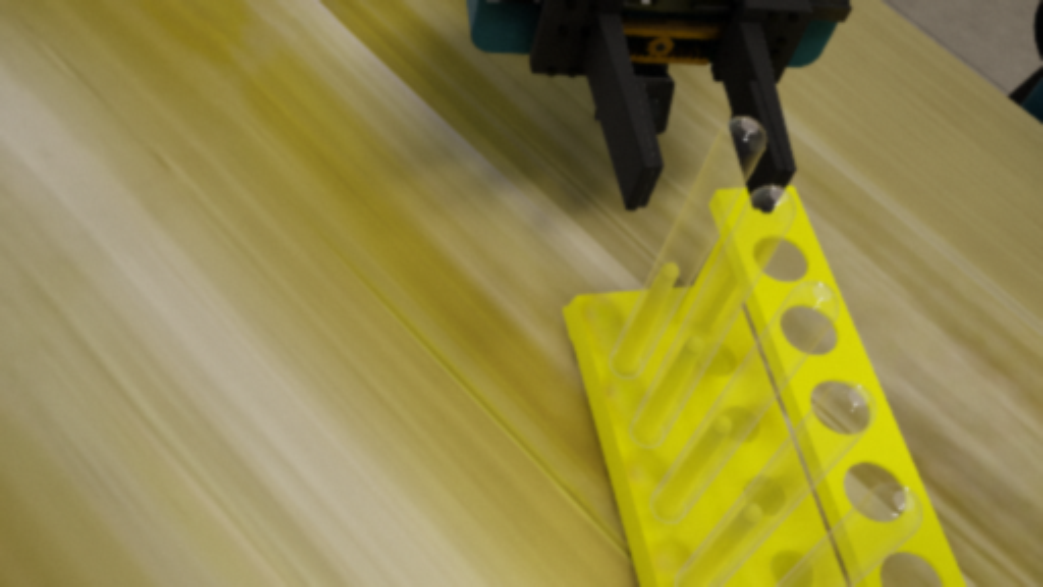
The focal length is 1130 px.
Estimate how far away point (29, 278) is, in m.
0.461
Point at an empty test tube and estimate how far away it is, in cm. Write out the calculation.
Pixel: (722, 184)
Edge pixels: (668, 238), (704, 257)
Span in pixels = sqrt((704 - 668)^2 + (257 - 238)^2) = 41 px
Physical span ≈ 1.4 cm
Distance = focal length * physical span / span in pixels = 1130 * 1.4 / 41 = 38.6 cm
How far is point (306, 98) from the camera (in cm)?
54.3
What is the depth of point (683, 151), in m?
0.570
